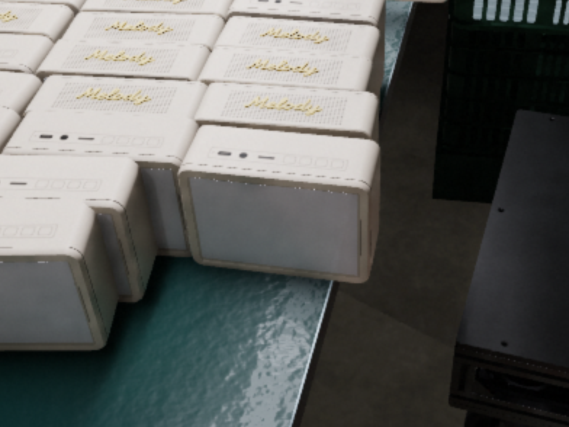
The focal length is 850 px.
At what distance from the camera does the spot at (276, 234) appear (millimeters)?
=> 634 mm
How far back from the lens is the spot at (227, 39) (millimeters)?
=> 736 mm
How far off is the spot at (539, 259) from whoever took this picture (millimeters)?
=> 1172 mm
